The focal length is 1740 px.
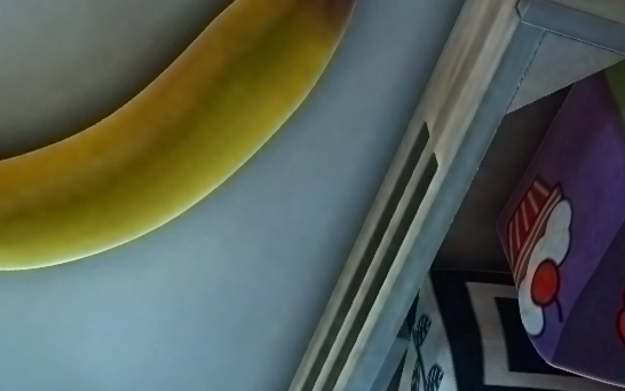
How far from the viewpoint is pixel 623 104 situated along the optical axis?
0.545 meters

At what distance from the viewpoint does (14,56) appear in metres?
0.571

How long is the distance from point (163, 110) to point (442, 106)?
0.295 feet

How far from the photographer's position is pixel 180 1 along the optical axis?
566 millimetres

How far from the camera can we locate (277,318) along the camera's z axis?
633 millimetres

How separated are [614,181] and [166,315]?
0.181 metres

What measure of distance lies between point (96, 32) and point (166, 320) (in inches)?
4.60

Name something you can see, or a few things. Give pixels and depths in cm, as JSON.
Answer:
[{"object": "yellow banana", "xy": [65, 202], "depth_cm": 55.7}]

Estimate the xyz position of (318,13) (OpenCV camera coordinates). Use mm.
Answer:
(2, -55, 533)

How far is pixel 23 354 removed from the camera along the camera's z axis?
24.89 inches

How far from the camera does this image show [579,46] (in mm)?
525

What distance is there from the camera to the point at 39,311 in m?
0.623

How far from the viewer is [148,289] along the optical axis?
2.041 ft

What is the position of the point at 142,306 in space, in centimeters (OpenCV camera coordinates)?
(-6.1, 4.0, 62.6)
